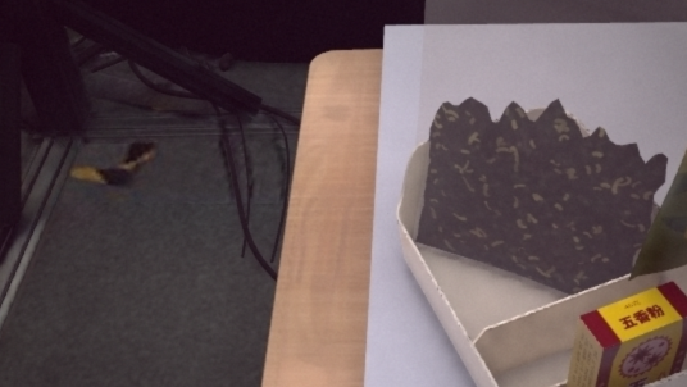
**Would you say the spot at pixel (10, 1) is behind the spot at pixel (144, 78), depth-wise, from the camera's view? Answer in JSON.**
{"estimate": false}

**For this image, determine the depth of the spot at pixel (144, 190). (Unit: meters) Answer in JSON.**
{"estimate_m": 1.63}

**From the camera, how far is the spot at pixel (128, 127) in meters? Answer in JSON.**
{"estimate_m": 1.74}

**Is the spot at pixel (30, 50) more distant from the camera than 3 m? Answer in JSON.**
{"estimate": false}

**Determine whether the spot at pixel (199, 150) is positioned farther from the camera than the spot at pixel (650, 262). Answer in JSON.**
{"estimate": true}

**What's the spatial distance between the spot at pixel (144, 190) and the spot at pixel (128, 127) in meters? Answer in JSON.**
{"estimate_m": 0.18}

